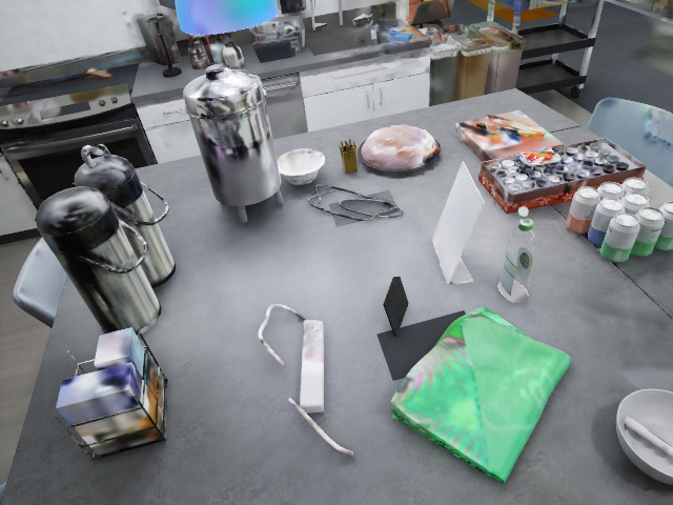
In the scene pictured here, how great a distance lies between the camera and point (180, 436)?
39.16 inches

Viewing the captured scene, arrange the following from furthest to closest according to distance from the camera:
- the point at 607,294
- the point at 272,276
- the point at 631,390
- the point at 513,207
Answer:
the point at 513,207 > the point at 272,276 > the point at 607,294 > the point at 631,390

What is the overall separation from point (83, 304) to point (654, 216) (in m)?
1.508

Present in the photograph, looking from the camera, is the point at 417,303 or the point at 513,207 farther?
the point at 513,207

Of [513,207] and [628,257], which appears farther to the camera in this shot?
[513,207]

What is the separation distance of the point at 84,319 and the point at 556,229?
1322mm

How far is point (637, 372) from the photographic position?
998mm

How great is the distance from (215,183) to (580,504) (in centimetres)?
120.5

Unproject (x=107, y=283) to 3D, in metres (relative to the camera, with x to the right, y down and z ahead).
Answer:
(-0.523, 0.071, 1.096)

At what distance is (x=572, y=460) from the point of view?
87.8 centimetres

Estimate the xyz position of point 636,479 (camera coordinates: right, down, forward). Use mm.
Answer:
(527, 398, 843)

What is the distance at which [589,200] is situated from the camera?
1.263m

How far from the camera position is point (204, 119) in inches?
51.57

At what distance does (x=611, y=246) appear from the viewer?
3.977ft

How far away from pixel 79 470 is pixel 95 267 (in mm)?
416

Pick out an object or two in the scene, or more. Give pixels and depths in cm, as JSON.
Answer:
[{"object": "airpot", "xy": [105, 267], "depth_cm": 105.7}, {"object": "tea box", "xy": [110, 383], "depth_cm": 88.5}, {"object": "green folded cloth", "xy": [495, 412], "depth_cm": 93.0}, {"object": "steel coffee urn", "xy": [235, 120], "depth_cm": 131.2}, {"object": "white sign", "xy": [450, 250], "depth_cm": 123.9}, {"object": "white power strip", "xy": [312, 380], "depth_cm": 103.0}]

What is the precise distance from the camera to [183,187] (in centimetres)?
174.0

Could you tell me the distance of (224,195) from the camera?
1.475m
